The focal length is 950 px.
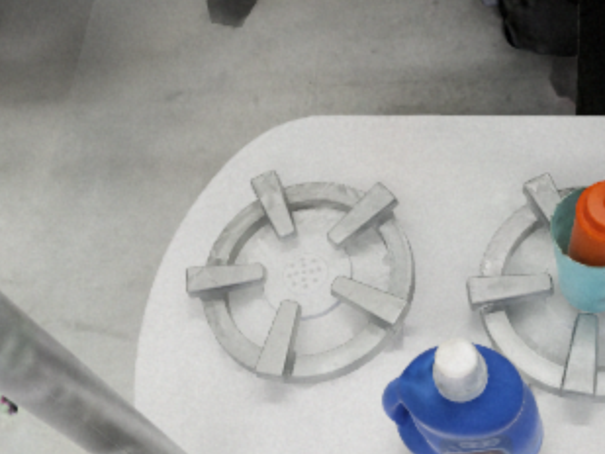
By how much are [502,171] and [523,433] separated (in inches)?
7.78

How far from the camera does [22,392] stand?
0.322 m

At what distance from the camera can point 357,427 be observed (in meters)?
0.538

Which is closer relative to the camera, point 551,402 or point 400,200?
point 551,402

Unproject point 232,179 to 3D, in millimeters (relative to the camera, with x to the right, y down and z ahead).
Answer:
(-46, -32, 639)

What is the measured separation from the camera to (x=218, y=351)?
0.580m

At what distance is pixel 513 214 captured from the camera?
56.7 centimetres

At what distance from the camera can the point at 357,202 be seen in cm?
58.0

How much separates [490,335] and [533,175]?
0.377ft

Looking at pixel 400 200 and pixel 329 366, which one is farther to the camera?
pixel 400 200

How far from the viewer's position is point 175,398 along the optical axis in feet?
1.877

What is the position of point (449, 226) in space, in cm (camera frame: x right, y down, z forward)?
(9.1, -0.1, 58.6)

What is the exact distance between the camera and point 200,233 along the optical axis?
0.624 metres

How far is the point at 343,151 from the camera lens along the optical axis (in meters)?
0.630

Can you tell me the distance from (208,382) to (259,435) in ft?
0.154

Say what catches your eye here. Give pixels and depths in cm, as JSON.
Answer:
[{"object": "teal cup", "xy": [576, 288], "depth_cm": 50.0}, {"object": "blue bottle", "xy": [455, 441], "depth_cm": 44.8}]

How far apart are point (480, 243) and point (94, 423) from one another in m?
0.289
